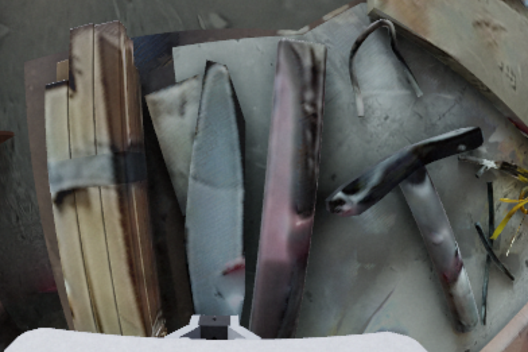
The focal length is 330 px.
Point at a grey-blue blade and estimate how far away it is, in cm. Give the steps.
Location: (216, 131)
Endpoints: (187, 191), (245, 191)
Size in pixels = 245 - 187 = 58 px
Physical size ≈ 3.5 cm
Distance from the camera = focal length · physical size / size in pixels = 330 · 3.5 / 58 = 19.9 cm
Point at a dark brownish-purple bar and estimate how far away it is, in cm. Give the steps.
Location: (274, 323)
Endpoints: (264, 188), (316, 193)
Size in pixels = √((316 - 264)² + (193 - 188)²) = 52 px
Physical size ≈ 3.1 cm
Distance from the camera = focal length · physical size / size in pixels = 330 · 3.1 / 52 = 19.7 cm
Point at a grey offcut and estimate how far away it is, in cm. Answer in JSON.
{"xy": [179, 130], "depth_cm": 19.6}
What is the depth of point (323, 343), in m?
0.144
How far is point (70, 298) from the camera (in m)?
0.181
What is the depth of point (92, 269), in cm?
17.7
